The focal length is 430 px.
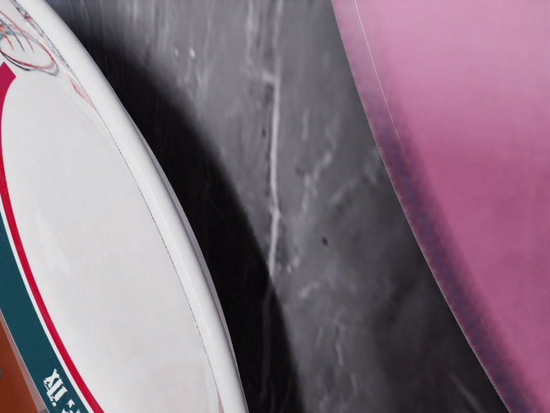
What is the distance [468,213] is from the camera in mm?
32

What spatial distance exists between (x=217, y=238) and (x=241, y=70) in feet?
0.14

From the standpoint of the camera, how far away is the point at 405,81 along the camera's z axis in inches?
1.24

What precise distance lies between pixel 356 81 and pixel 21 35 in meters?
0.11

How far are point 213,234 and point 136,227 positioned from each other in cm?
2.6

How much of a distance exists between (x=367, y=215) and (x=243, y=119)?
0.03 m

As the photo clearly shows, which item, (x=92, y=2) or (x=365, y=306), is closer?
(x=365, y=306)

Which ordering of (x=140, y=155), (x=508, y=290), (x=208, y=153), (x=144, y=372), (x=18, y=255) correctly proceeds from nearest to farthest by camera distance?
(x=508, y=290)
(x=140, y=155)
(x=208, y=153)
(x=144, y=372)
(x=18, y=255)

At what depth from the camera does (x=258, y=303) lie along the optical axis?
0.338 feet

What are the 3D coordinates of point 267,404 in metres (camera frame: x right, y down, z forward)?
(-0.002, 0.053, 0.114)

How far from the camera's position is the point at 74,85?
107 mm

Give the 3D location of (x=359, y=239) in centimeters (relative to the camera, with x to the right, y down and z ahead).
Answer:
(1.5, 0.6, 7.5)

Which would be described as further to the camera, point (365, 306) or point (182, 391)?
point (182, 391)

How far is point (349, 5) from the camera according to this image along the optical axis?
0.03m

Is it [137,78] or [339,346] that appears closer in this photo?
[339,346]

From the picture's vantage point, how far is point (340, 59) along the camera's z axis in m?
0.07

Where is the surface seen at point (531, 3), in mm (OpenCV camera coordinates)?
(21, -17, 35)

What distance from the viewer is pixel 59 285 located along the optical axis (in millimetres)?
193

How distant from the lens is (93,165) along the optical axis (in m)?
0.13

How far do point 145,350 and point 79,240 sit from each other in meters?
0.05

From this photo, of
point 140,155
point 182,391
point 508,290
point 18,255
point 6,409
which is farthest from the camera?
point 6,409

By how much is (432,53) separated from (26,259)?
0.22 meters

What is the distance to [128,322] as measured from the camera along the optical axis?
14.7 cm
